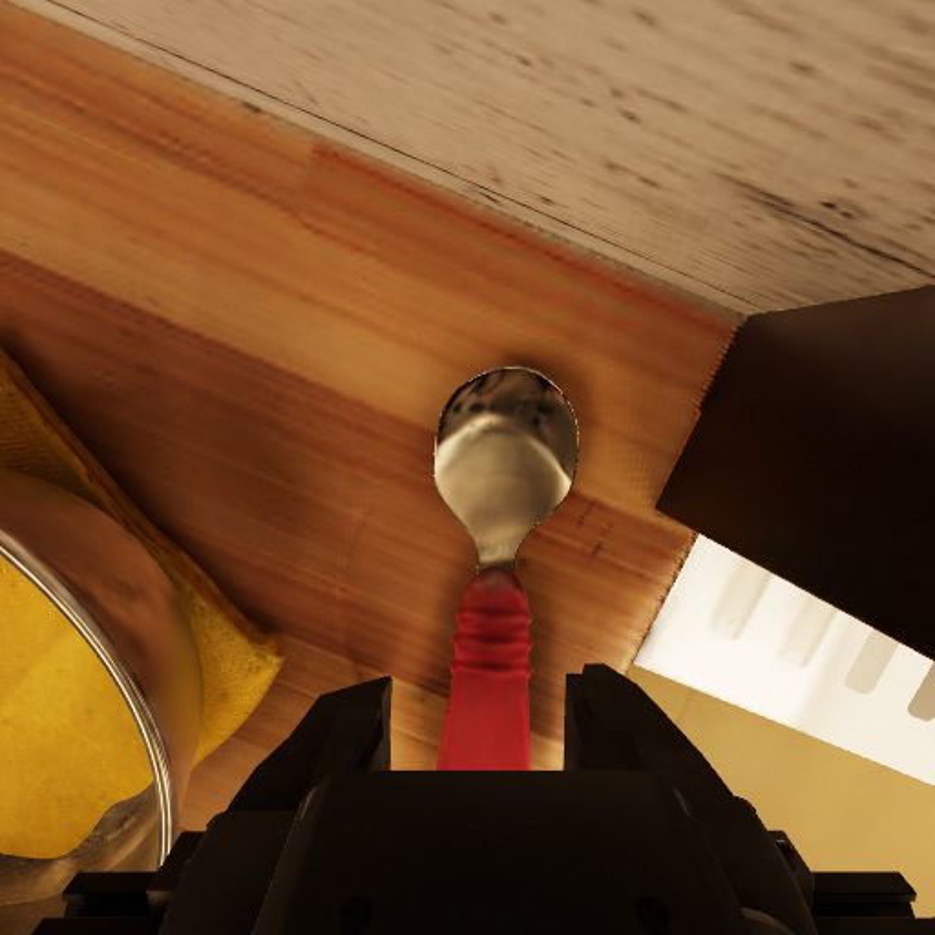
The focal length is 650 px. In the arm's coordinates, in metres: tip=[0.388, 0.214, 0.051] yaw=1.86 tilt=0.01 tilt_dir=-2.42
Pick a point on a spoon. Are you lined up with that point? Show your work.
Spoon: pixel (519, 411)
Spot straight below the gripper: (475, 657)
Offset right in the image ≈ 0.010 m
Offset up in the image ≈ 0.054 m
Image right, in the arm's axes = (cos(yaw), sin(yaw)) = (cos(1.86), sin(1.86)) = (-0.285, 0.958)
Image up, in the arm's axes = (-sin(yaw), cos(yaw)) = (-0.958, -0.285)
Move = offset right · image right + offset up · image up = 0.010 · (-0.285, 0.958) + 0.054 · (-0.958, -0.285) = (-0.055, -0.006) m
Target = tip + move = (0.388, 0.214) + (-0.055, -0.006) = (0.333, 0.208) m
Length of the move = √((-0.055)² + (-0.006)²) = 0.055 m
Lined up (within 0.02 m)? 0.055 ≥ 0.02, so no
